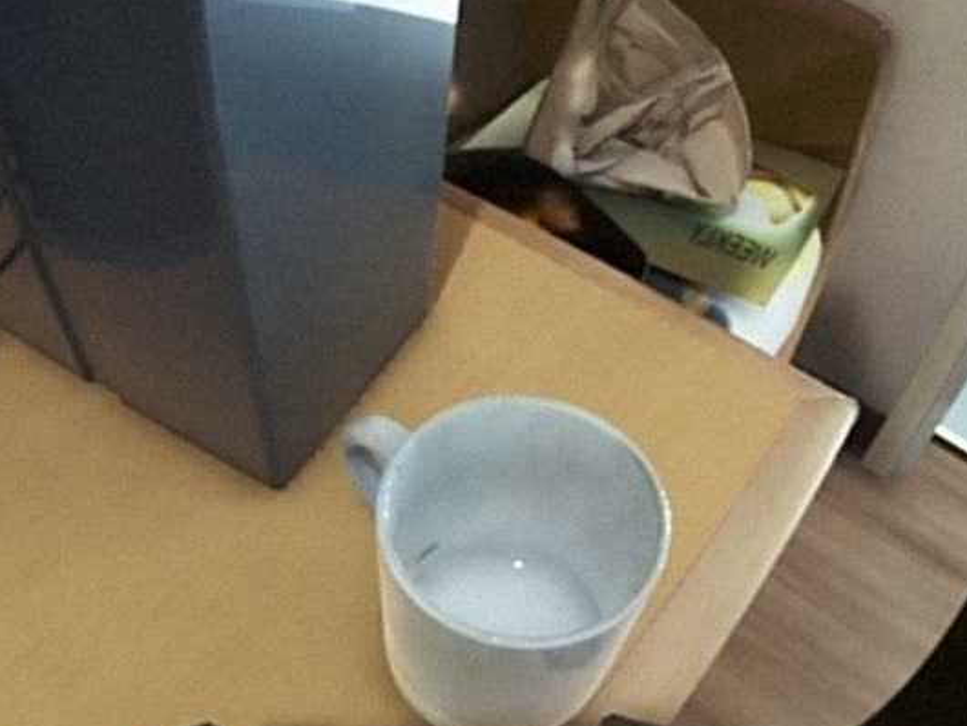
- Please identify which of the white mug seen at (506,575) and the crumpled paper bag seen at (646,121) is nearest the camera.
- the white mug
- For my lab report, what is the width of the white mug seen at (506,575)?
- ~3.0 inches
